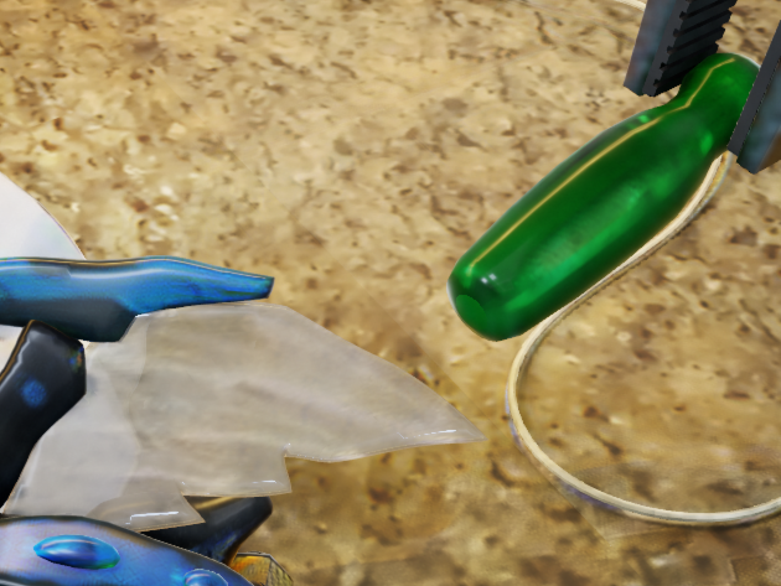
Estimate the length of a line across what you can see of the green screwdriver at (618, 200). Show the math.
Real size ≈ 2.3 cm
Endpoints: (576, 151), (651, 238)
Apparent size = √((651 − 576)² + (238 − 151)²) = 115 px
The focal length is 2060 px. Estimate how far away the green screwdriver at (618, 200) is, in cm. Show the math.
Depth = focal length × real size / apparent size = 2060 × 2.3 / 115 = 41.2 cm
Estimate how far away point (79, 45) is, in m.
0.799
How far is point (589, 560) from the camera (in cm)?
56.4
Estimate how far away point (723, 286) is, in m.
0.654
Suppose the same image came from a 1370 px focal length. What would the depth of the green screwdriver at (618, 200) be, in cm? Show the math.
Depth = focal length × real size / apparent size = 1370 × 2.3 / 115 = 27.4 cm
